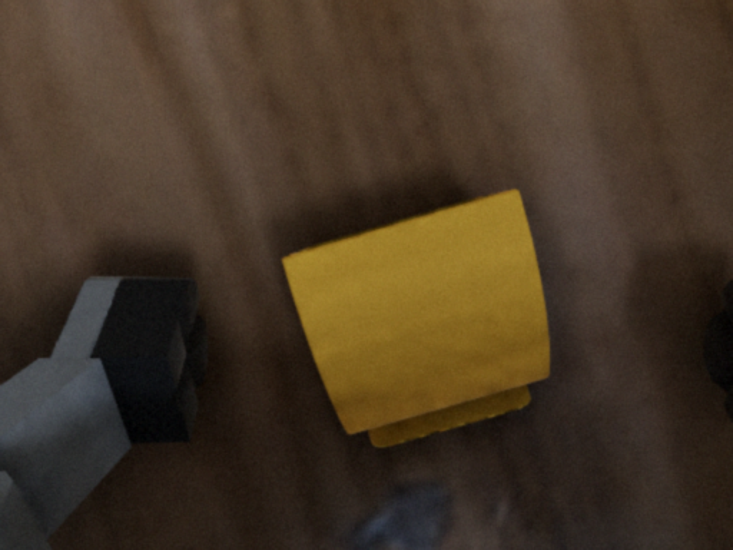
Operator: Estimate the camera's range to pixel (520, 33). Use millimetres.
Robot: 121 millimetres
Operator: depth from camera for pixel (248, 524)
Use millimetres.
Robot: 128 millimetres
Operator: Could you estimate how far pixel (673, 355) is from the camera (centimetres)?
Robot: 12.5 centimetres
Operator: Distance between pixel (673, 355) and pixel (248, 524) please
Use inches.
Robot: 3.2 inches
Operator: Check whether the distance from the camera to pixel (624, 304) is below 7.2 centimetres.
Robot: no
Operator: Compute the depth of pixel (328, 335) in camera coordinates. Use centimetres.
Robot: 9.4 centimetres
